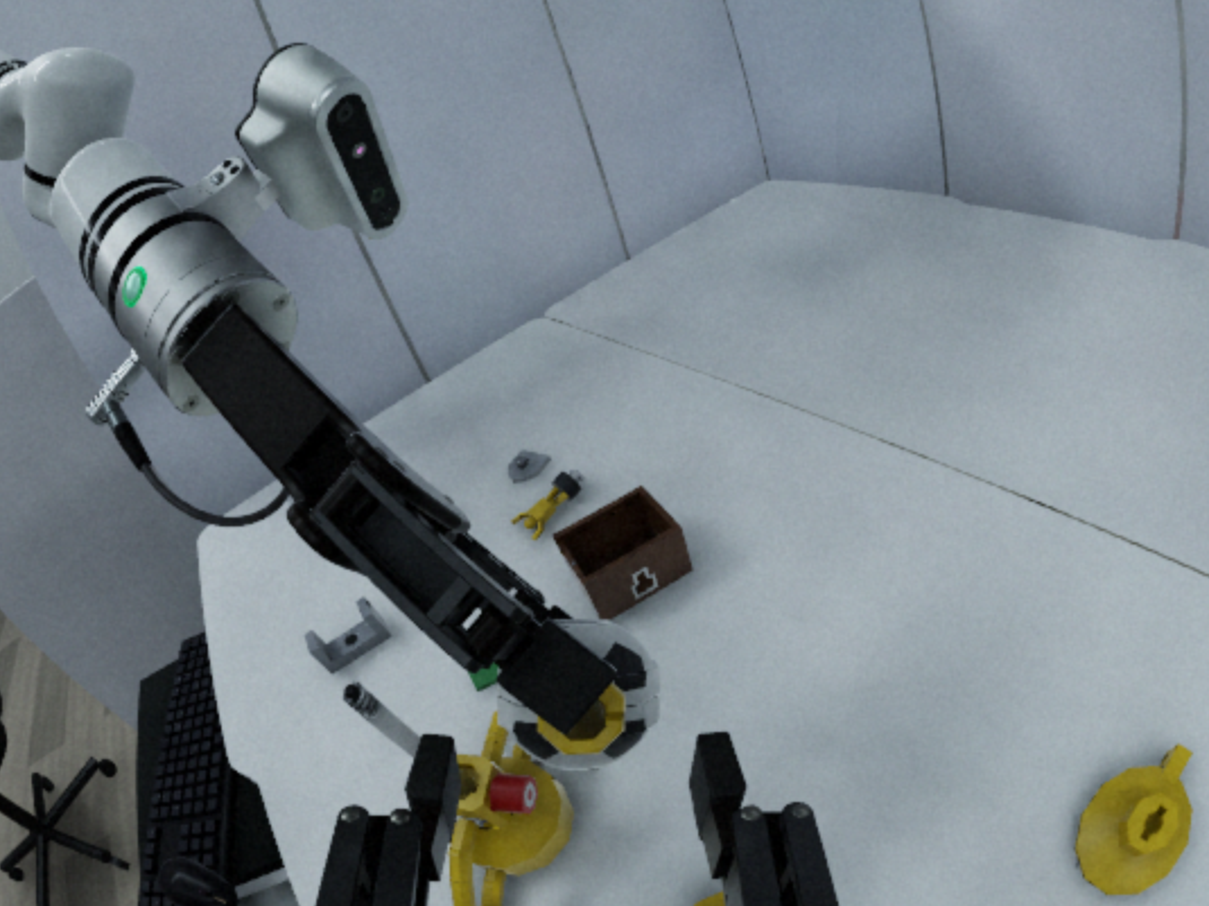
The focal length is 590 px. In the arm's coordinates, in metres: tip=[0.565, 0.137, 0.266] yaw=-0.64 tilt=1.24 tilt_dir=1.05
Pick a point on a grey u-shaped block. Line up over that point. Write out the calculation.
Grey u-shaped block: pixel (373, 633)
Where the gripper would land: (698, 888)
Offset right in the image ~ -0.237 m
Offset up in the image ~ 0.211 m
Image right, in the arm's axes = (cos(yaw), sin(yaw)) = (cos(-0.64), sin(-0.64)) = (0.802, -0.597)
Image up, in the arm's axes = (-sin(yaw), cos(yaw)) = (0.597, 0.802)
Move = offset right * image right + offset up * image up = -0.237 * (0.802, -0.597) + 0.211 * (0.597, 0.802) = (-0.064, 0.311) m
Target = tip + move = (0.565, 0.137) + (-0.064, 0.311) = (0.501, 0.448) m
Length of the move = sqrt((-0.064)**2 + 0.311**2) = 0.318 m
Lined up to begin with (within 0.02 m)? 0.318 >= 0.02, so no
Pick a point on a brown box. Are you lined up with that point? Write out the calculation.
Brown box: pixel (642, 536)
Where the gripper would land: (698, 888)
Offset right in the image ~ -0.009 m
Offset up in the image ~ 0.272 m
Image right, in the arm's axes = (cos(yaw), sin(yaw)) = (cos(-0.64), sin(-0.64)) = (0.802, -0.597)
Image up, in the arm's axes = (-sin(yaw), cos(yaw)) = (0.597, 0.802)
Move = offset right * image right + offset up * image up = -0.009 * (0.802, -0.597) + 0.272 * (0.597, 0.802) = (0.155, 0.224) m
Target = tip + move = (0.565, 0.137) + (0.155, 0.224) = (0.720, 0.361) m
Length of the move = sqrt(0.155**2 + 0.224**2) = 0.272 m
Lined up (within 0.02 m)? 0.272 >= 0.02, so no
